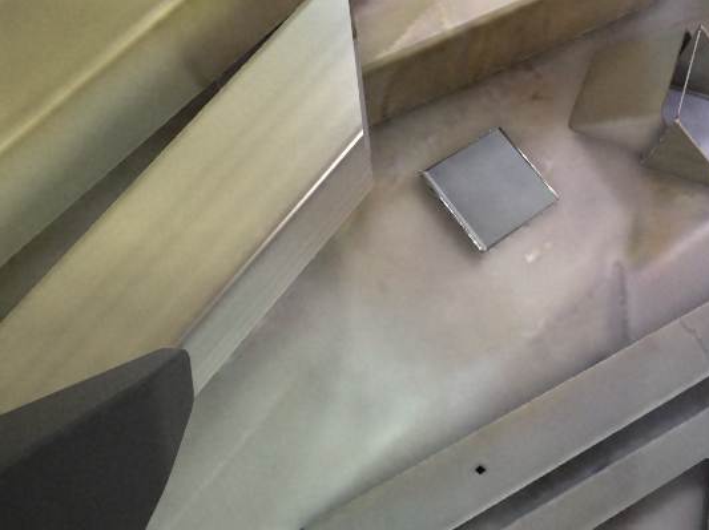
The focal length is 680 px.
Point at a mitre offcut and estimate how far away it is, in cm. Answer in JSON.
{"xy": [635, 83], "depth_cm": 30.0}
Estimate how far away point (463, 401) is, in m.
0.283
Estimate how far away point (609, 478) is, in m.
0.265
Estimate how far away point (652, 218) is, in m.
0.306
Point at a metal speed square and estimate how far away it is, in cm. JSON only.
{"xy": [431, 493], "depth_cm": 26.6}
